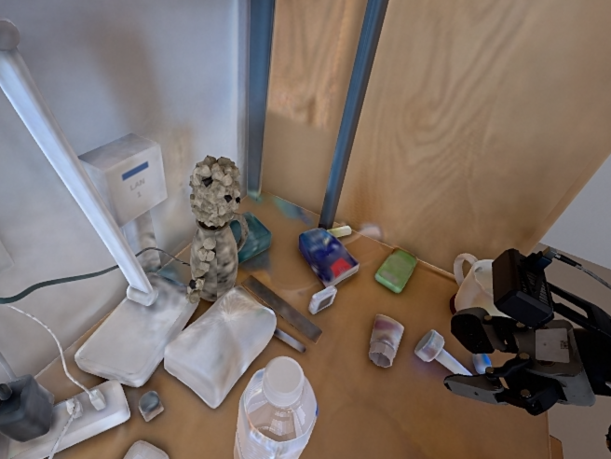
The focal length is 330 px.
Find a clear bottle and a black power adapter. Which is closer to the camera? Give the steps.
Clear bottle: at (271, 431), depth ≈ 23.2 cm
Black power adapter: at (21, 397), depth ≈ 30.4 cm
Depths: 23.2 < 30.4
Closer: clear bottle
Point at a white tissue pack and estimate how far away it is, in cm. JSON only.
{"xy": [222, 351], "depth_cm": 38.6}
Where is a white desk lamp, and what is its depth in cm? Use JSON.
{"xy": [148, 332], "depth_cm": 42.7}
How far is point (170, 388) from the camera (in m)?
0.404
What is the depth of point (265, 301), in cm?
51.1
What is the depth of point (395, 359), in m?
0.461
